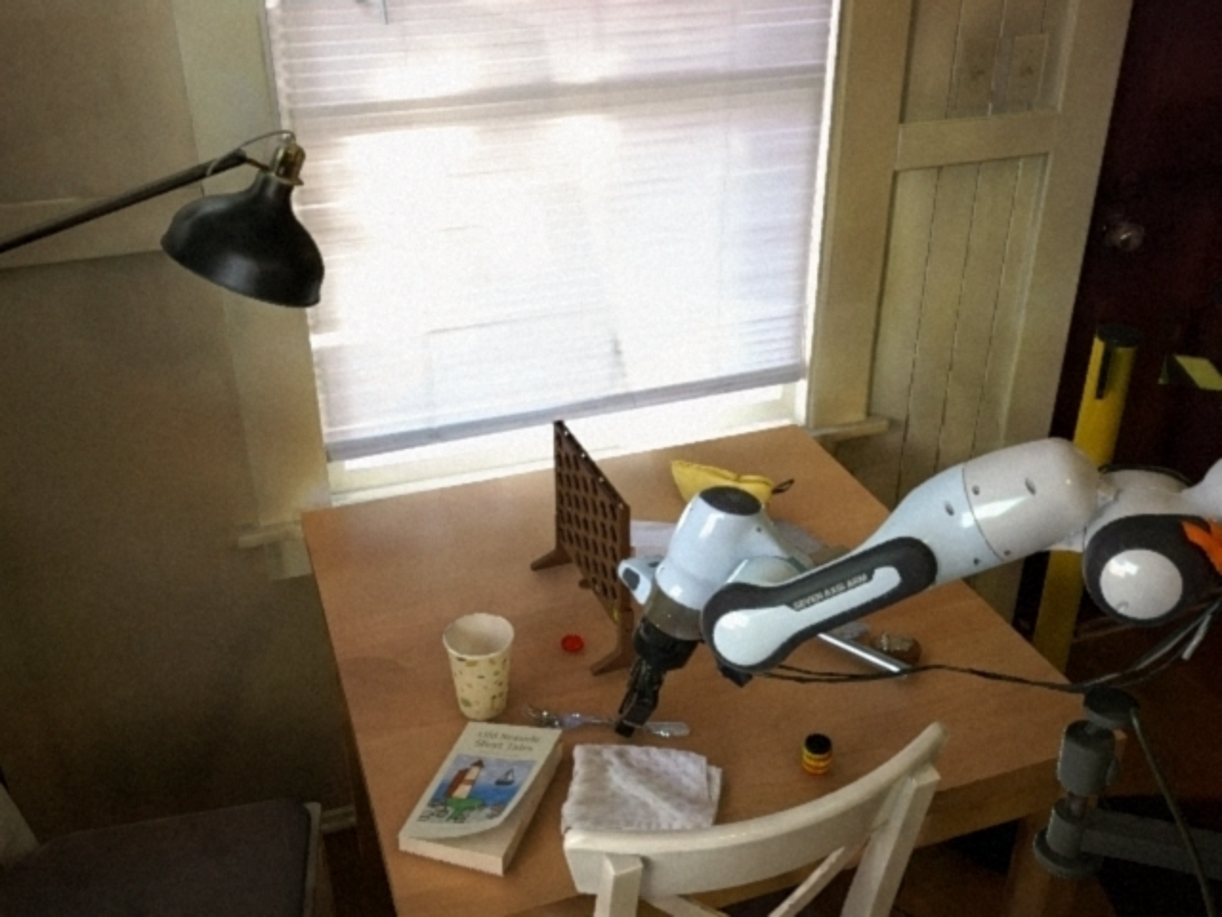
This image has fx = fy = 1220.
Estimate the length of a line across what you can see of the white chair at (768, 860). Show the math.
Real span ≈ 36.5 cm
Edge pixels: (596, 910), (925, 815)
Span in the image = √((925 − 596)² + (910 − 815)²) = 342 px
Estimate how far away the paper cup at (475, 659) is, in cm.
152.5
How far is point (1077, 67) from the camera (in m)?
2.126
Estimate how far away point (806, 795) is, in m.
1.427
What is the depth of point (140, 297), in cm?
178.7
